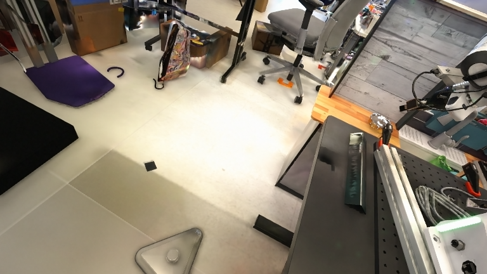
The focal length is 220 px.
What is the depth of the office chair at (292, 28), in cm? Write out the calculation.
Physical size ~ 58.7 cm
Endpoints: (268, 15), (333, 51)
Apparent size = sqrt((333 - 268)**2 + (51 - 15)**2) = 74 px
Depth = focal length * physical size / apparent size = 220 * 58.7 / 74 = 174.5 cm
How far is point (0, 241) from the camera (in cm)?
86.9
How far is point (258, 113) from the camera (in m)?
1.753
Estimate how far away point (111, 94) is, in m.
1.509
